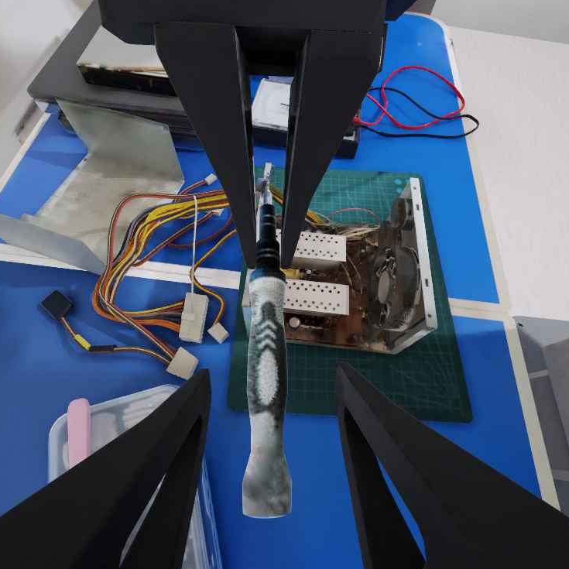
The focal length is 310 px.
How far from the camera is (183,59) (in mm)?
76

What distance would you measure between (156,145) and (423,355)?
0.356 metres

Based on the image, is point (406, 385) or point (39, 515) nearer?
point (39, 515)

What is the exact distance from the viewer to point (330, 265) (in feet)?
1.039

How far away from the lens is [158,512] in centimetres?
8.3

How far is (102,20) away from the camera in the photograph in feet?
0.245

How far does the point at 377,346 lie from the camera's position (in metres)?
0.300

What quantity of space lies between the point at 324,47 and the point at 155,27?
41 mm

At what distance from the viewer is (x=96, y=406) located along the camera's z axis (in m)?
0.223

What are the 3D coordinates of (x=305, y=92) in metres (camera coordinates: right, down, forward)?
(0.006, -0.052, 0.084)

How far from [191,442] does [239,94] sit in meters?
0.100

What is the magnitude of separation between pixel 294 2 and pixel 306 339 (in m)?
0.250

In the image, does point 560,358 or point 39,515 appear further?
point 560,358

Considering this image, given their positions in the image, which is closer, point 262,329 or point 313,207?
point 262,329

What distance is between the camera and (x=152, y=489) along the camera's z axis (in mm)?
62

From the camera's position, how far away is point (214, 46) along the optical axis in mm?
74

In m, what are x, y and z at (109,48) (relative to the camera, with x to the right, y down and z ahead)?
(-0.212, -0.286, 0.373)
